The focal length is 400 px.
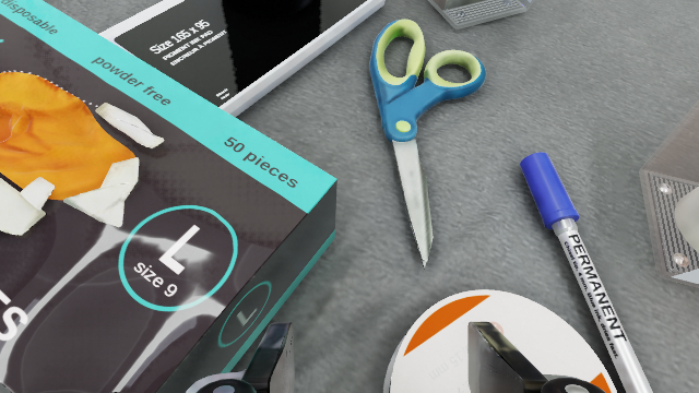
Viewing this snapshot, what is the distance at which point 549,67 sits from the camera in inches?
12.72

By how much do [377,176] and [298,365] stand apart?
12.0 centimetres

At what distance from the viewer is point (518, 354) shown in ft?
0.318

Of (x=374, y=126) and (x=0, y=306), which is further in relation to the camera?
(x=374, y=126)

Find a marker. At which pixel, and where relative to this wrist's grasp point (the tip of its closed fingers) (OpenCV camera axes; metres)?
(597, 297), offset (0.119, 0.005, 0.082)

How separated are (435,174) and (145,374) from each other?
0.620 feet

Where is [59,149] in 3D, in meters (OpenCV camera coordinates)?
(-0.131, -0.021, 0.180)

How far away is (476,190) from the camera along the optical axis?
254 mm

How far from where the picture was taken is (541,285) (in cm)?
22.3

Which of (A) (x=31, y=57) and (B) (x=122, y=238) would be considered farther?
(A) (x=31, y=57)

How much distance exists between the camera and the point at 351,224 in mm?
233

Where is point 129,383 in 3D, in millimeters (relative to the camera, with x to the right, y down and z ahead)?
(-74, 63, 134)

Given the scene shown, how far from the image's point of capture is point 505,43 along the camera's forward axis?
336 millimetres

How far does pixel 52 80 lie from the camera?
0.196 meters

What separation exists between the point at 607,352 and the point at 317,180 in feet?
0.574

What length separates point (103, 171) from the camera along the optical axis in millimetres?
176

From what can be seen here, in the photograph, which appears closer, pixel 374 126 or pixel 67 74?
pixel 67 74

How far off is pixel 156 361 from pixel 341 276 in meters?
0.100
